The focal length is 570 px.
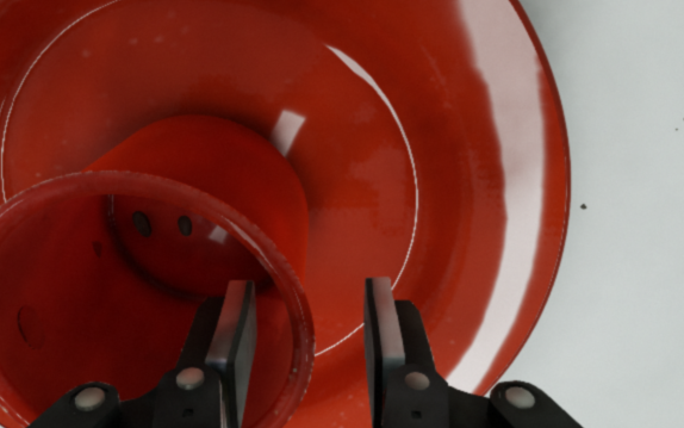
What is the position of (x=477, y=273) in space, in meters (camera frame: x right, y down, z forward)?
(0.050, 0.022, 0.214)

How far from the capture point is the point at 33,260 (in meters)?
0.17

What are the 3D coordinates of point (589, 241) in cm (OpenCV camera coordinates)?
(10.2, 1.1, 24.0)

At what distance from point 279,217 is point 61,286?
79 mm

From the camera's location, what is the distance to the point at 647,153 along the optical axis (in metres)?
0.22

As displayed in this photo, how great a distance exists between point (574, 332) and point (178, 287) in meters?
0.17

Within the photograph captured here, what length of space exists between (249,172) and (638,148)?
153 mm

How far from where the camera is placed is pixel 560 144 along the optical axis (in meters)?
0.19

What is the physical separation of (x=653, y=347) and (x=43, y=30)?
28.0 centimetres

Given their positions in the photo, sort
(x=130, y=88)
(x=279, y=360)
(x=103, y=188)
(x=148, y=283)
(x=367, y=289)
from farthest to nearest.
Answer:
(x=148, y=283)
(x=130, y=88)
(x=279, y=360)
(x=367, y=289)
(x=103, y=188)

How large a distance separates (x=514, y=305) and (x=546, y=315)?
49 mm

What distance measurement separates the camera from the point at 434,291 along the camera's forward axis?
22.5cm

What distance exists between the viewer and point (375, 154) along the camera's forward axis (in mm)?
213

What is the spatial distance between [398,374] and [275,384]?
0.06 m

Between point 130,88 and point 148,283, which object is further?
point 148,283

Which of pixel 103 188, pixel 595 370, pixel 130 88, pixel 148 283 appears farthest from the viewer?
pixel 595 370

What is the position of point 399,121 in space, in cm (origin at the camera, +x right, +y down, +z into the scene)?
(2.1, -3.4, 20.8)

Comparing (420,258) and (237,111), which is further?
(420,258)

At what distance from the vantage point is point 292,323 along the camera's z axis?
143 mm

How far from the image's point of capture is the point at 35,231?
16.1 cm

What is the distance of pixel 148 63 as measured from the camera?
19.8cm

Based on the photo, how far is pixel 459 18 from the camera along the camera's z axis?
0.570 ft

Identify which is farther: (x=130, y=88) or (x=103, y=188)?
(x=130, y=88)
